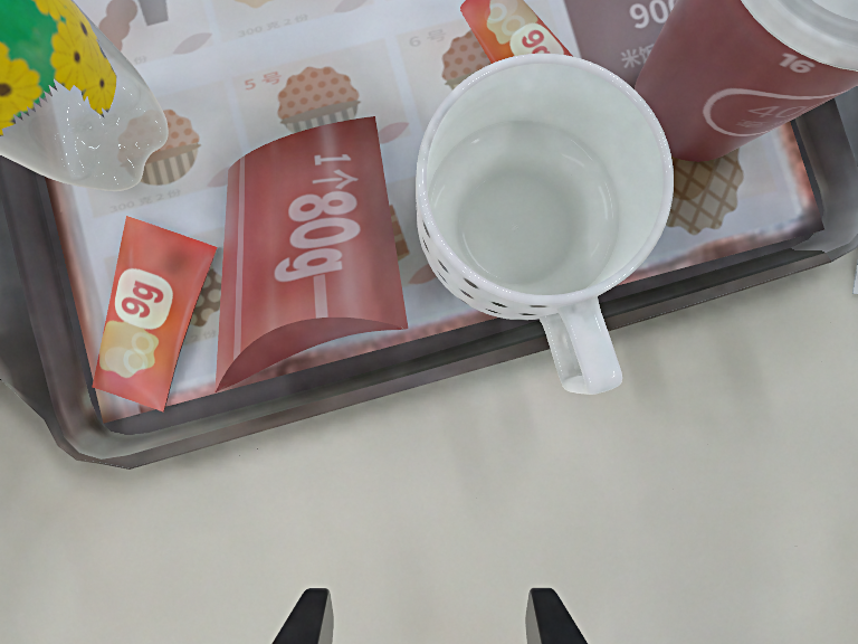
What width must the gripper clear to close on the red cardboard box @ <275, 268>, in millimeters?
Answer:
Around 78mm
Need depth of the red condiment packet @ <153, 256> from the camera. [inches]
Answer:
Around 11.1in
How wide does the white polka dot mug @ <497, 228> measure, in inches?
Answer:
Around 3.4in
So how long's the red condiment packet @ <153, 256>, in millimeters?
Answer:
Around 82mm
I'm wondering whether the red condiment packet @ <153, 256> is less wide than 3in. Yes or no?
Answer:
Yes
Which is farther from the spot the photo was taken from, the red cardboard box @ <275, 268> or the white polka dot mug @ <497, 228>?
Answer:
The white polka dot mug
